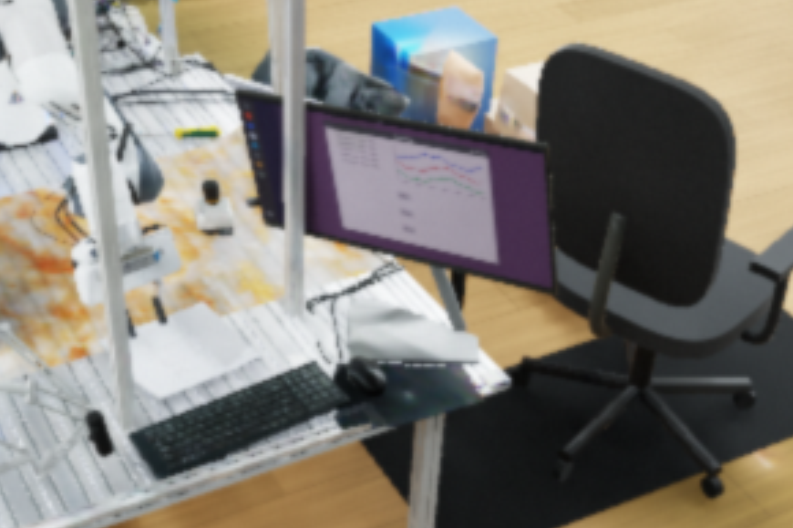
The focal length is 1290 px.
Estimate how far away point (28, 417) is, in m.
2.25
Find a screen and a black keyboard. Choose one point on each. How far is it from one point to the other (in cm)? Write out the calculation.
Screen: at (474, 184), depth ~ 211.2 cm
Black keyboard: at (195, 447), depth ~ 217.1 cm
Gap in the image plane ~ 63.5 cm
Depth gap = 217.1 - 211.2 = 5.9 cm
Distance = sqrt(gap in the image plane**2 + depth gap**2) = sqrt(63.5**2 + 5.9**2) = 63.8 cm
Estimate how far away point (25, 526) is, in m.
2.03
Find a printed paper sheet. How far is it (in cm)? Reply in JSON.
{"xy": [192, 351], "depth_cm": 239.3}
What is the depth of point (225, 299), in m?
2.53
